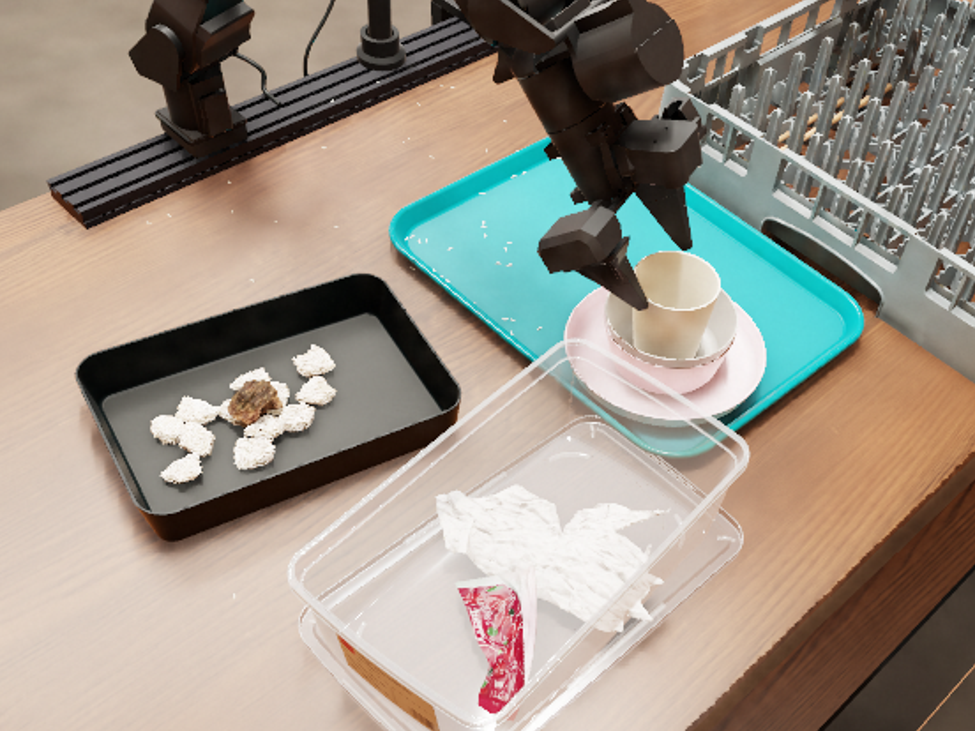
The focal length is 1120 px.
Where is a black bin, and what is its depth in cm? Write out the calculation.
Location: (377, 376)
Endpoints: (111, 456), (425, 337)
Apparent size = sqrt((425 - 111)**2 + (456 - 337)**2) = 336 px
True size ~ 27.2 cm
Depth = focal length * true size / apparent size = 1120 * 27.2 / 336 = 90.7 cm
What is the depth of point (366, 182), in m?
1.148
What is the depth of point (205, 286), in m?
1.031
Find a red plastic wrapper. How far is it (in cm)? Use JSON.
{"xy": [502, 611], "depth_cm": 83.0}
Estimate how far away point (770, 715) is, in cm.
83.5
